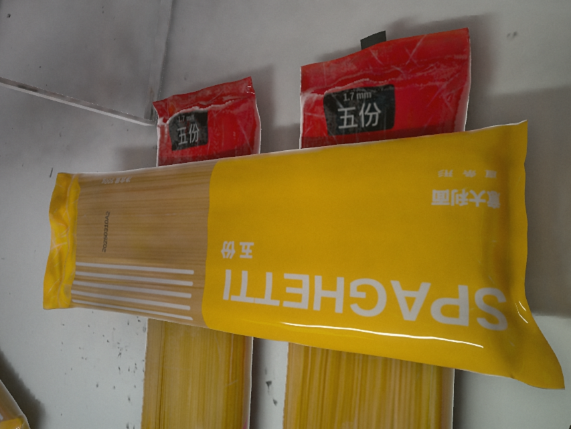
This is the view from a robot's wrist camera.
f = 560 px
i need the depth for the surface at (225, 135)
29.0 cm
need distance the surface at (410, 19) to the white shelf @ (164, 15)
18.7 cm
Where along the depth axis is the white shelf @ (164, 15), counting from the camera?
37.6 cm
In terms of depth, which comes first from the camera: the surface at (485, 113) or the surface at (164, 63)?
the surface at (485, 113)
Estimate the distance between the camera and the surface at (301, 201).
23.2 cm
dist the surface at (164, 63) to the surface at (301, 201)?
19.3 cm
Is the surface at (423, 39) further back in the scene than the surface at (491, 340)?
yes
